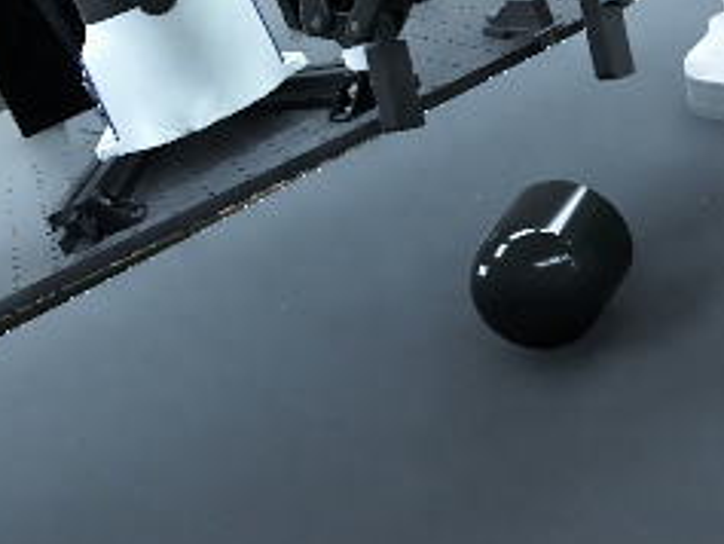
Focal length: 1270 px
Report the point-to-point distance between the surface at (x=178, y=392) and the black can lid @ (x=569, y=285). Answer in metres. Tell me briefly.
~0.221 meters
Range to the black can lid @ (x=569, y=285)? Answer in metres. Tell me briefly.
Somewhere near 0.457 meters.
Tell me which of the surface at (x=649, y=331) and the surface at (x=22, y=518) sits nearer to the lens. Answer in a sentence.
That's the surface at (x=649, y=331).
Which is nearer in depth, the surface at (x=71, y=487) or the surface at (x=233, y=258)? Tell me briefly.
Looks like the surface at (x=71, y=487).
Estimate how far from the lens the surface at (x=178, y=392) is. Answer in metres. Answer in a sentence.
The depth is 0.600 meters.
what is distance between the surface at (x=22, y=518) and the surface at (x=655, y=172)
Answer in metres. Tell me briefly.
Around 0.327 meters.
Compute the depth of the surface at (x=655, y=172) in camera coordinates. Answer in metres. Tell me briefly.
Close to 0.607 meters.
